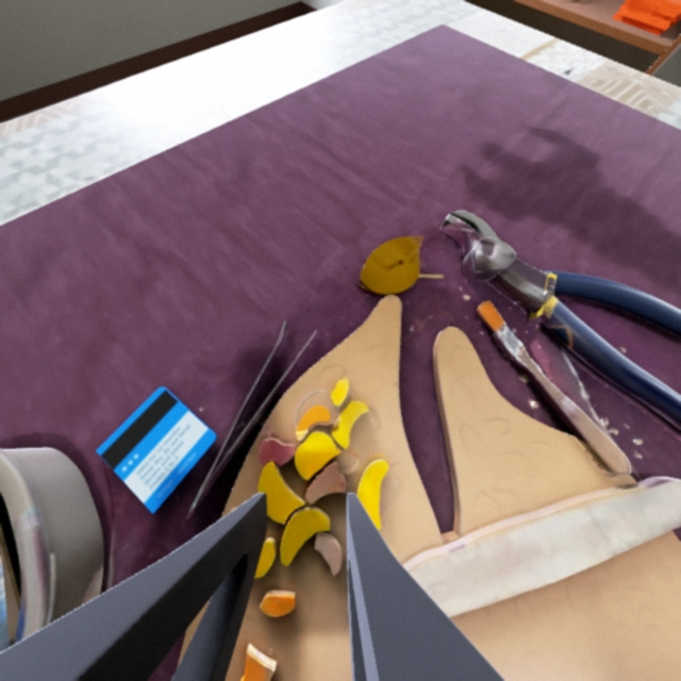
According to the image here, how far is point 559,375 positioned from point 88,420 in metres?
0.320

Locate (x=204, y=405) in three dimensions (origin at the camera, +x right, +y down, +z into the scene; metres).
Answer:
(-0.090, 0.044, 0.134)

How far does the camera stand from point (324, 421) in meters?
0.122

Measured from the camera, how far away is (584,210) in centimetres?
19.6

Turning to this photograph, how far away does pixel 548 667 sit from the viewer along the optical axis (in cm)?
9.4

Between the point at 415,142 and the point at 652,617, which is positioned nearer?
the point at 652,617

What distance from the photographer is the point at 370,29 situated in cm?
31.4

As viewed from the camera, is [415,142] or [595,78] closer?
[415,142]

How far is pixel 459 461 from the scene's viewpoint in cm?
12.0

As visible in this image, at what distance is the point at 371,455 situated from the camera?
0.394 feet

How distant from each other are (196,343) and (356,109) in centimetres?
32.4

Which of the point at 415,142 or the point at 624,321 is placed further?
the point at 415,142

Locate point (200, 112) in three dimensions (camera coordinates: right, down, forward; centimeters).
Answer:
(-16.6, -27.1, 23.9)

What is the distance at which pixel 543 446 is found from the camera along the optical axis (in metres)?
0.123

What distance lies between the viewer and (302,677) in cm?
9.2

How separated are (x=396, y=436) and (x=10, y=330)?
0.942ft

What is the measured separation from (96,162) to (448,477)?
1.397 feet
